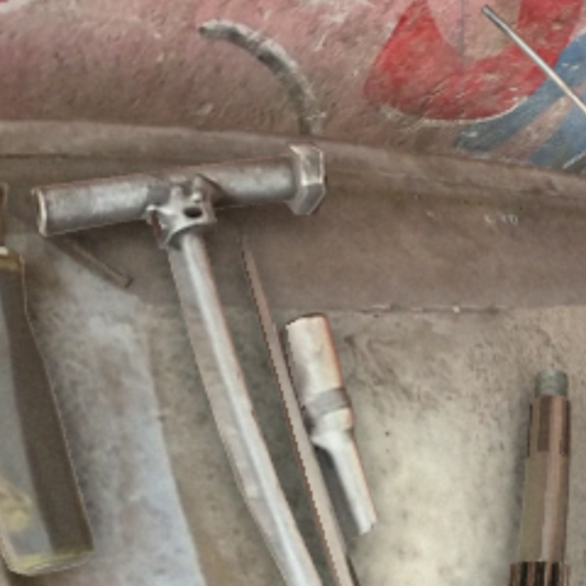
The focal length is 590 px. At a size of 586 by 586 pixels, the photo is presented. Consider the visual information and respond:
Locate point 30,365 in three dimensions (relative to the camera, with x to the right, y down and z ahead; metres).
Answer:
(-0.088, 0.023, 0.185)

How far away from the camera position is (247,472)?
199 millimetres

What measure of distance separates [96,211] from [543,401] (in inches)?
8.46

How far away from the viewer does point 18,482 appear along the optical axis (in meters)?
0.163

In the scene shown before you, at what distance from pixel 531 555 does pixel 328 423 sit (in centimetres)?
10.6

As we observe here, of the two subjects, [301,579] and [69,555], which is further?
[301,579]

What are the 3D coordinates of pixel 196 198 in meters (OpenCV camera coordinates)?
(-0.039, -0.037, 0.232)

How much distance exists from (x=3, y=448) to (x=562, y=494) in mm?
221

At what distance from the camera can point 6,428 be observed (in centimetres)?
16.9

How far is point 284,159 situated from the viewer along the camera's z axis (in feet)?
0.829

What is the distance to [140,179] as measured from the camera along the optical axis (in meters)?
0.229

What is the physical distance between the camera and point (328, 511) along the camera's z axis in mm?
203

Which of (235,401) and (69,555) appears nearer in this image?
(69,555)

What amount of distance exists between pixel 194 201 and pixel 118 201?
0.098 ft

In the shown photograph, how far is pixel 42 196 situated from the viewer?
0.211 meters

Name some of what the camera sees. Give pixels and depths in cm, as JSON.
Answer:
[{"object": "deep socket", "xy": [306, 347], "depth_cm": 22.4}]

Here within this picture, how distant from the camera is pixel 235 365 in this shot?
21.6 cm

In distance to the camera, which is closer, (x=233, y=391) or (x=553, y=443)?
(x=233, y=391)
